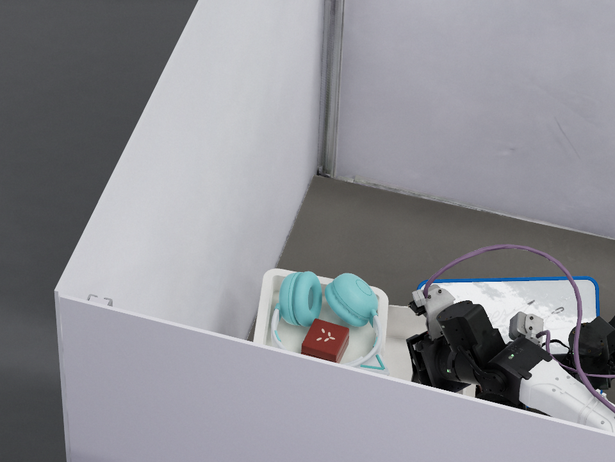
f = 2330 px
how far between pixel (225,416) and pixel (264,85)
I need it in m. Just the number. 0.93
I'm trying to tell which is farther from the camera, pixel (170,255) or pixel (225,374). pixel (170,255)
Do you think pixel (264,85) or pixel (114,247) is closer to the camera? pixel (114,247)
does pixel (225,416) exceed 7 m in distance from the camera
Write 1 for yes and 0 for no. 0
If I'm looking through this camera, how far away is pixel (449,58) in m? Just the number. 3.99
